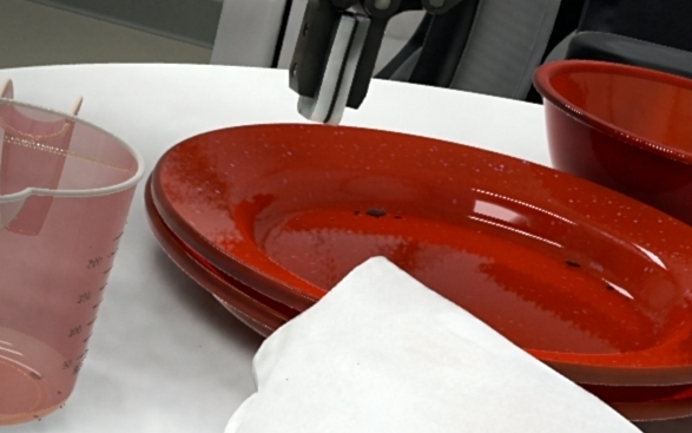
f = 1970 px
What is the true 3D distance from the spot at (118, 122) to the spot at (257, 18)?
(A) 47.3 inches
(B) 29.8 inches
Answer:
A
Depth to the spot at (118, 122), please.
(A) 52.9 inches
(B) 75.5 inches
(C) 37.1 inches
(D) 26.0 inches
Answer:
C
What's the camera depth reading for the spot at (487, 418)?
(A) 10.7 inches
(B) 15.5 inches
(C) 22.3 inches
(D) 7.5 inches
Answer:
C
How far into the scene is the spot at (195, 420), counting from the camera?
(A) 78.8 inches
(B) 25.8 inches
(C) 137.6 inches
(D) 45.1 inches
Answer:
B
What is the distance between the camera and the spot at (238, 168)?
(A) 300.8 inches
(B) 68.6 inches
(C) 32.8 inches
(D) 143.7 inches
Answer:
C
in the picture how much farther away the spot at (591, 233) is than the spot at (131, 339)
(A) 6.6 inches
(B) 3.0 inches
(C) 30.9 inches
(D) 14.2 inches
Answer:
A
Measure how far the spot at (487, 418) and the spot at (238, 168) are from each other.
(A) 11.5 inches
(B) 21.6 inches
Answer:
A
